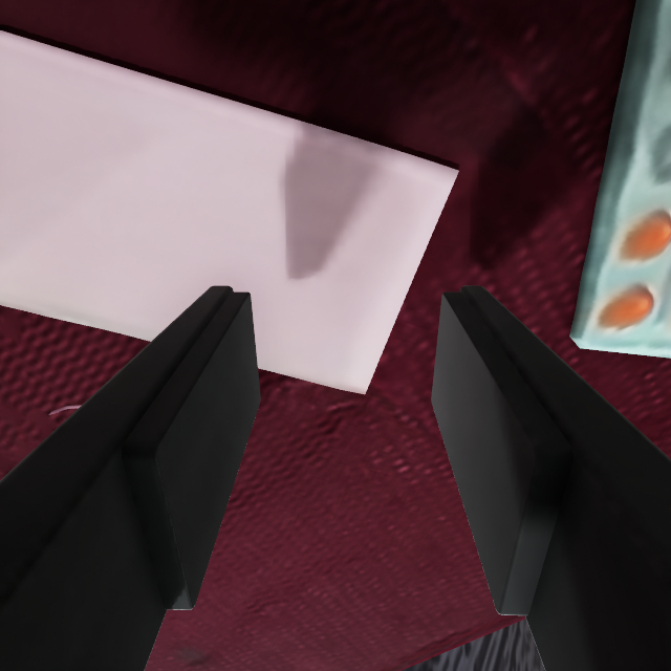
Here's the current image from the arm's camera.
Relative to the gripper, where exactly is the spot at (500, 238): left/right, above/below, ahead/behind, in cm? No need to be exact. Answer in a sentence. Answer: The fingertips need to go 4 cm to the right, 1 cm up and 3 cm forward.
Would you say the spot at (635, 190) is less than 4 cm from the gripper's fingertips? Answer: No
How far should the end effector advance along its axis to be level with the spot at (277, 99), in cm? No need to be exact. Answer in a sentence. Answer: It's 3 cm.
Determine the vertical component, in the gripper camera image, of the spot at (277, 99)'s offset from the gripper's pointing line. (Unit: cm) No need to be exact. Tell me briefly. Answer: 4 cm up.
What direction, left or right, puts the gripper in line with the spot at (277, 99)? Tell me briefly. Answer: Confirmed: left.
